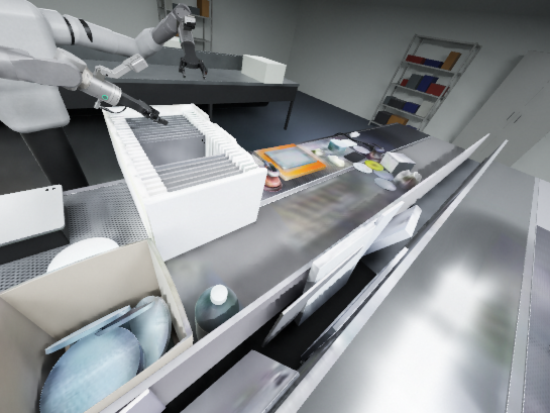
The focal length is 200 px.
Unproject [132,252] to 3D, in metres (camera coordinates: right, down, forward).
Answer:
(-0.280, 0.087, 0.373)

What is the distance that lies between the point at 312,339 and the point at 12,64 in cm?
93.6

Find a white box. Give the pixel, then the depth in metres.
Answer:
[400,164], 1.352 metres

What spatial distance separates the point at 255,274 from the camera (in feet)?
2.078

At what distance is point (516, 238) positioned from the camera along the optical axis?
3.703 feet

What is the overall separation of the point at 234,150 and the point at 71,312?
0.579 meters

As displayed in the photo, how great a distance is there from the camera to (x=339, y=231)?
0.864 meters

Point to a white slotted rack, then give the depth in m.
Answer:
(229, 206), 0.611 m

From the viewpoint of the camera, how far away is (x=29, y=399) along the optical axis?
263 mm

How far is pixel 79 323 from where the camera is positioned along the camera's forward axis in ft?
1.270

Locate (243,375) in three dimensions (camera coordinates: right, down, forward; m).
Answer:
(-0.067, 0.324, 0.408)

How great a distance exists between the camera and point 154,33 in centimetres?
81.4

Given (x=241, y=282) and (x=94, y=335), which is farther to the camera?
(x=241, y=282)

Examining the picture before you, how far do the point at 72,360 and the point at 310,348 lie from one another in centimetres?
42.5

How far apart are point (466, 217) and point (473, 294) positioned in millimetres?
563

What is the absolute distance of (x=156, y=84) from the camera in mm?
1971

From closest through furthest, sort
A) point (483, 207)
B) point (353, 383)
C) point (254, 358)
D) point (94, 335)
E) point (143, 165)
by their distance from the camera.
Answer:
1. point (94, 335)
2. point (254, 358)
3. point (353, 383)
4. point (143, 165)
5. point (483, 207)

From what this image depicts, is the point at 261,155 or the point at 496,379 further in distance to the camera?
the point at 261,155

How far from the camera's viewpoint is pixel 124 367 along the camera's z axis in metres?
0.317
